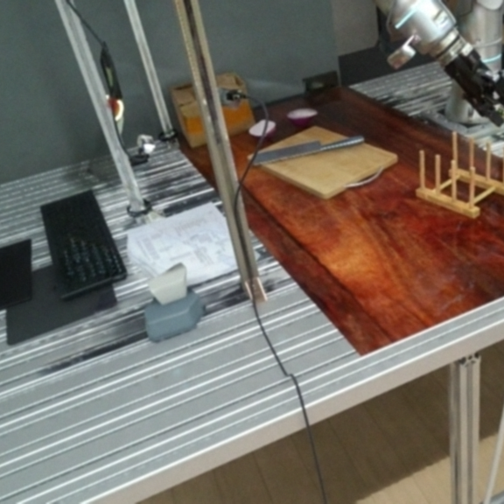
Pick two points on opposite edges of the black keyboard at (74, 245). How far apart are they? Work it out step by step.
Actual size ≈ 13.1 cm
Endpoints: (50, 254), (110, 232)
Size in the image = √((110 − 50)² + (254 − 232)²) = 64 px
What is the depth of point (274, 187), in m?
1.420
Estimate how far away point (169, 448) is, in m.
0.813
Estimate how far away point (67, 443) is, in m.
0.845
